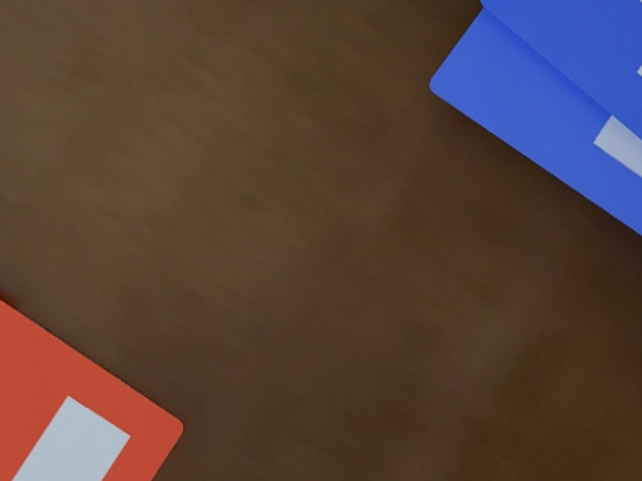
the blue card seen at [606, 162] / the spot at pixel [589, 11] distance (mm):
37
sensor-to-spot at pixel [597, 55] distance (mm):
513
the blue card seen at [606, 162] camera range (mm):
510
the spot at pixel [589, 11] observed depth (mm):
515
